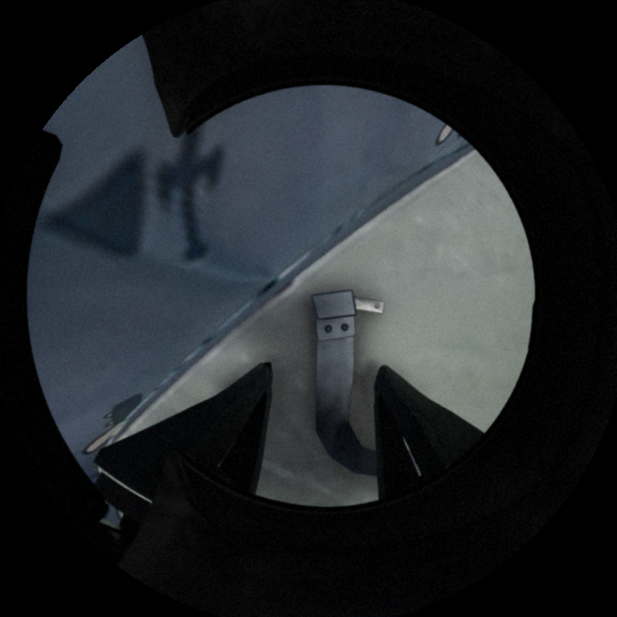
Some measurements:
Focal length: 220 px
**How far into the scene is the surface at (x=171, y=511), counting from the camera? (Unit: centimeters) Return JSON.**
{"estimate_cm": 0.9}

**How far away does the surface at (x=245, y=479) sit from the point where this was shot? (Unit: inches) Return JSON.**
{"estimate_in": 2.6}

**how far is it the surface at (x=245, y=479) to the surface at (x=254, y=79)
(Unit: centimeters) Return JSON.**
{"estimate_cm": 10.4}

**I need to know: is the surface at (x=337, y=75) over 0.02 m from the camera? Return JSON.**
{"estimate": false}

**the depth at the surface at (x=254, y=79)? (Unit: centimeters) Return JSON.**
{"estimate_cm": 0.9}

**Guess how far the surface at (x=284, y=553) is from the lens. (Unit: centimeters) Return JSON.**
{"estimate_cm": 1.1}

